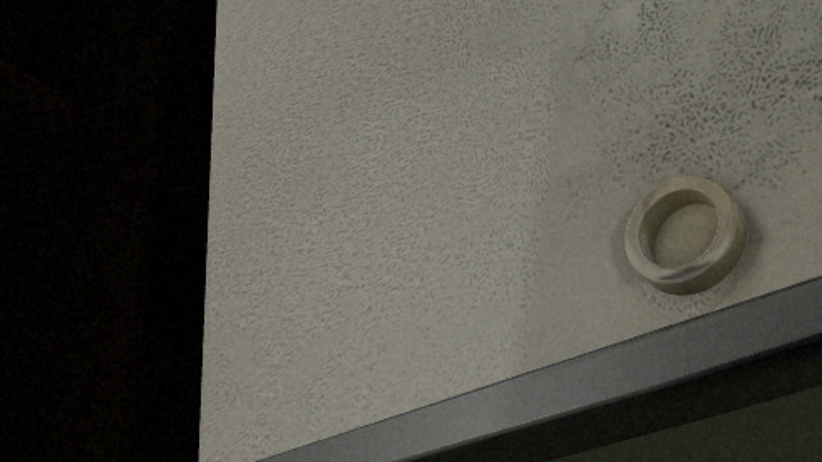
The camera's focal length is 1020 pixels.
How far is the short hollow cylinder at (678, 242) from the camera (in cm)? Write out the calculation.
Actual size: about 6.2 cm
Edge pixels: (644, 277), (729, 192)
Apparent size = sqrt((729 - 644)^2 + (277 - 192)^2) = 120 px
Distance = focal length * actual size / apparent size = 1020 * 6.2 / 120 = 52.7 cm
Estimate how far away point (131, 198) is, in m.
1.341
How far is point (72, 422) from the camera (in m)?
1.231
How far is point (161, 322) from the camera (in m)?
1.774
